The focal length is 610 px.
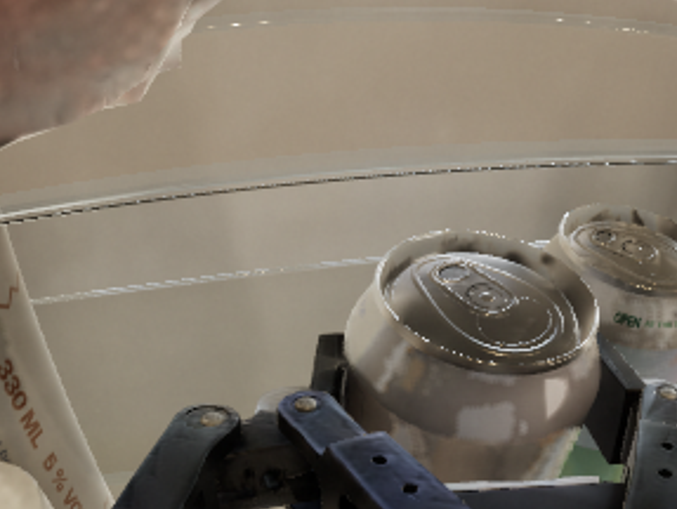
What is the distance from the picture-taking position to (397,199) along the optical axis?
218mm

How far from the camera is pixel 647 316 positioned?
16.4cm

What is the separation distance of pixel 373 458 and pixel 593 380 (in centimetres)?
6.6

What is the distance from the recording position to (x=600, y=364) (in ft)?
0.459

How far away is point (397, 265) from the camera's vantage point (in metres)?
0.155

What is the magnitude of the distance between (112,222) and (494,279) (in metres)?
0.130

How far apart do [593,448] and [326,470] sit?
0.431ft

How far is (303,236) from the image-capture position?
0.720ft

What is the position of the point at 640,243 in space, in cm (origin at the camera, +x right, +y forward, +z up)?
(10.0, 18.7, 0.5)

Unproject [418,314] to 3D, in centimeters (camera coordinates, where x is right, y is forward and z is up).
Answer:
(1.8, 13.7, -1.4)

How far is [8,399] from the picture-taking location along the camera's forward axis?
15.7cm

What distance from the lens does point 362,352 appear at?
5.43 inches

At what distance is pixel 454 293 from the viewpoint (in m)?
0.142

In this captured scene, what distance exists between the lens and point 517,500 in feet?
0.303

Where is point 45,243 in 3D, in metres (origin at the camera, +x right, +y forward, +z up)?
(-0.103, 0.201, 0.005)

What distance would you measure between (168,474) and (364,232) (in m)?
0.139

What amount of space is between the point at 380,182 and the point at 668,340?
10.9 cm
